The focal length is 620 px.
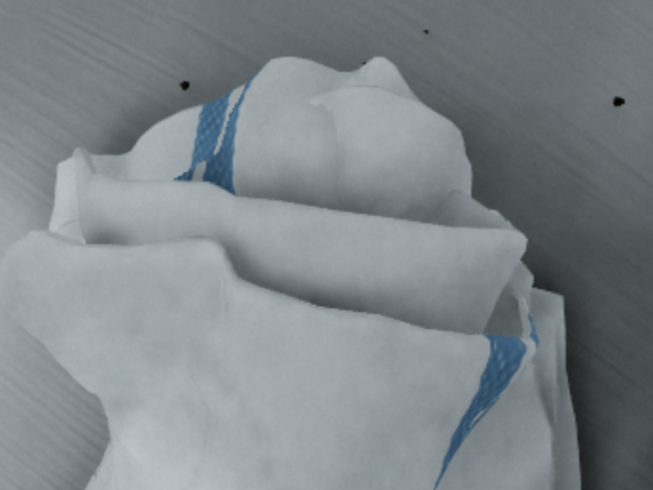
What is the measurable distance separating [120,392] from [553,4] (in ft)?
0.516

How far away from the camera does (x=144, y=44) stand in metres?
0.171

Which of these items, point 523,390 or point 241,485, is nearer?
point 241,485

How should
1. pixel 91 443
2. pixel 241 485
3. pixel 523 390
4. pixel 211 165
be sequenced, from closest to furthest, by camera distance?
pixel 241 485 < pixel 211 165 < pixel 523 390 < pixel 91 443

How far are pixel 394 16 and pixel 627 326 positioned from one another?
111 millimetres

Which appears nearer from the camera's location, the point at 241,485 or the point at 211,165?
the point at 241,485

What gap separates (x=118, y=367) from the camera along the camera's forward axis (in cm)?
9.0

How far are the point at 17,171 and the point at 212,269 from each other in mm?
129

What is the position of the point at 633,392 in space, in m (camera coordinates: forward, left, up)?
(0.162, -0.090, -0.041)

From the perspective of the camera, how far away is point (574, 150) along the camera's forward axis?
16.6cm

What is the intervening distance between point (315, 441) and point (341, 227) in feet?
0.086

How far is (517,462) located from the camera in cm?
13.4

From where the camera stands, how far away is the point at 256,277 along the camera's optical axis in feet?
0.245

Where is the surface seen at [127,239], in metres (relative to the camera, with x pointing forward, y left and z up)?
(0.078, 0.026, 0.001)

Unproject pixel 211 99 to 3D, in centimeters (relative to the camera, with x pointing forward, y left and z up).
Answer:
(17.0, 3.2, 4.1)

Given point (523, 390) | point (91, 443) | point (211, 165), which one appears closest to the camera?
point (211, 165)

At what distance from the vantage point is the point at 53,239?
73 mm

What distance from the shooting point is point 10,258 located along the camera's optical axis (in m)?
0.073

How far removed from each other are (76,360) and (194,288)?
3.2cm

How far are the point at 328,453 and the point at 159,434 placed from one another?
0.039 metres

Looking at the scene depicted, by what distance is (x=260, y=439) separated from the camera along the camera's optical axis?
69 mm

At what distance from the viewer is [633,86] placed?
16.6cm

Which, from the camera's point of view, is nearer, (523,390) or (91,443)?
(523,390)
